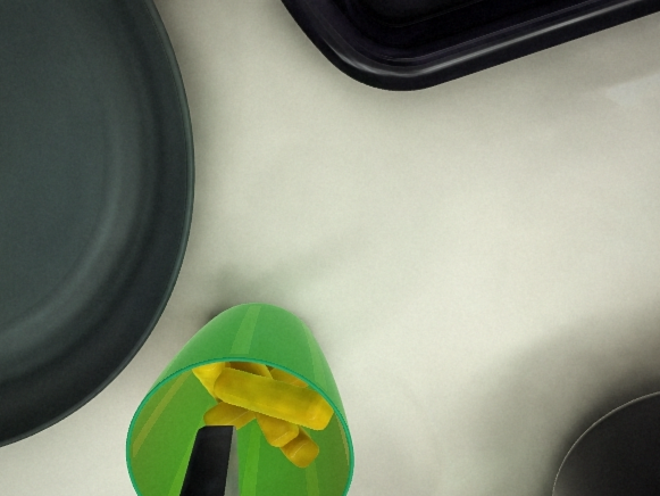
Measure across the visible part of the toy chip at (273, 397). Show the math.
Real size: about 1.3 cm
Edges: (268, 415), (278, 381)
Size in the image = sqrt((278 - 268)^2 + (415 - 381)^2) = 35 px
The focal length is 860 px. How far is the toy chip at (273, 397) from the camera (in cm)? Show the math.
Distance = focal length * real size / size in the image = 860 * 1.3 / 35 = 31.9 cm
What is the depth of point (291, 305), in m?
0.358
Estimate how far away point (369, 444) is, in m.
0.380
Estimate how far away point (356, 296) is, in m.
0.355
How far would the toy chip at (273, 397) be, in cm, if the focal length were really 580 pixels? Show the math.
Distance = focal length * real size / size in the image = 580 * 1.3 / 35 = 21.5 cm
